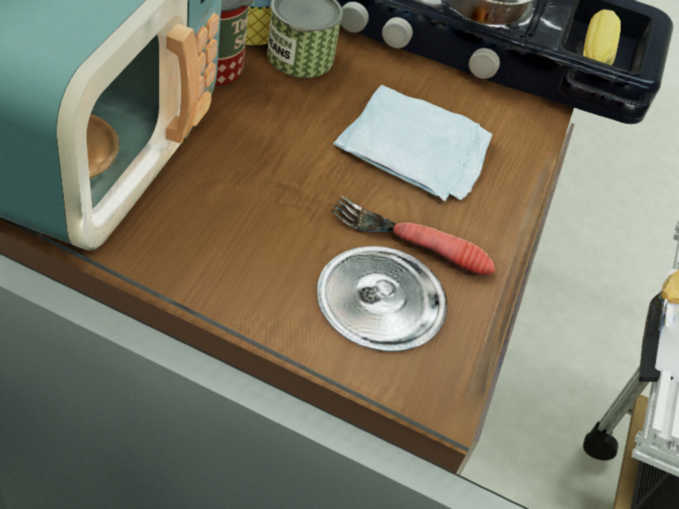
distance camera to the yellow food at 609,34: 823mm
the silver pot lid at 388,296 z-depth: 617mm
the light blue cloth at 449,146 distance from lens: 743mm
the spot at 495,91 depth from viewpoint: 819mm
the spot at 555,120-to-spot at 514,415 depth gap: 643mm
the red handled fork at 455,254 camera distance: 649mm
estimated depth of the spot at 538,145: 775mm
